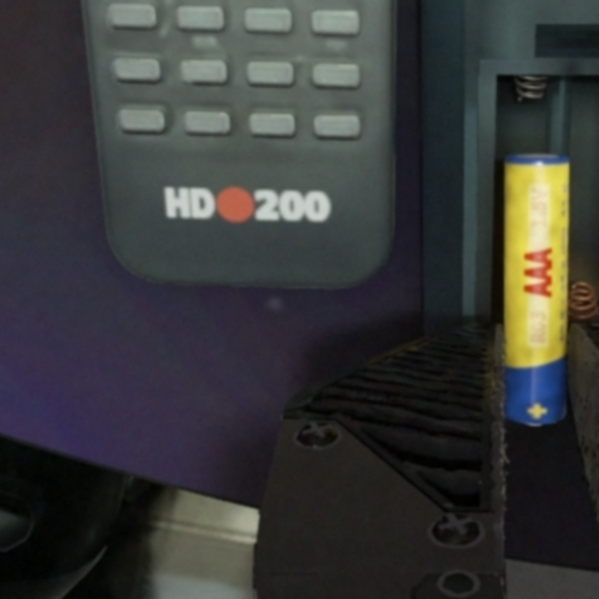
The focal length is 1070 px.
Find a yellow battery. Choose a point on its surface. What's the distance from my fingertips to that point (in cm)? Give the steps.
Where the fingertips would meet: at (534, 348), depth ~ 17.8 cm
Yellow battery: at (527, 361), depth ~ 17.1 cm
Forward = object depth - fingertip depth = 17.1 - 17.8 = -0.7 cm
Right of the fingertips ~ -0.2 cm
Down from the fingertips ~ 0.1 cm
Distance = sqrt(forward**2 + right**2 + down**2) = sqrt((-0.7)**2 + (-0.2)**2 + 0.1**2) = 0.7 cm
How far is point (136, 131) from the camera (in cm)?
16.9
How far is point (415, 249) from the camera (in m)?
0.211
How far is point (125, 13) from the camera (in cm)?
16.1
